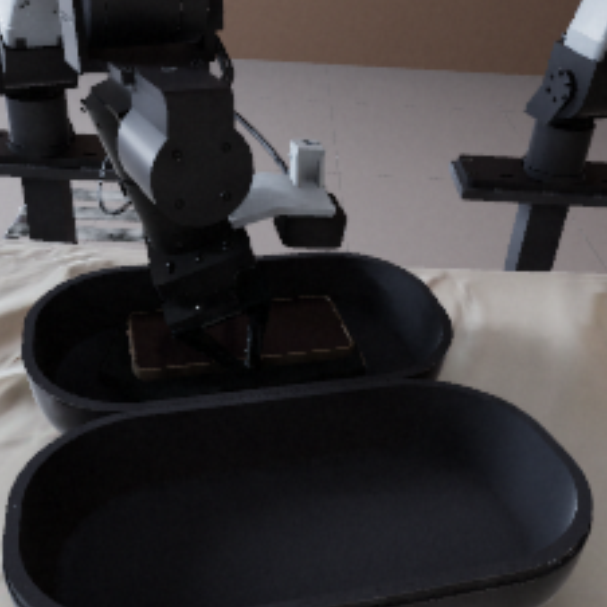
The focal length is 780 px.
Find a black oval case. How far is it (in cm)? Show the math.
Location: (363, 468)
Opposite edges: (5, 507), (516, 405)
Size in pixels = √((516 − 5)² + (507 − 405)²) = 521 px
Actual size ≈ 29.4 cm
Distance from the camera = focal length × actual size ÷ size in pixels = 780 × 29.4 ÷ 521 = 44.0 cm
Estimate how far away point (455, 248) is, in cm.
184.0
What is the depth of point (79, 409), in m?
0.465
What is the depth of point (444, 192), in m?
2.103
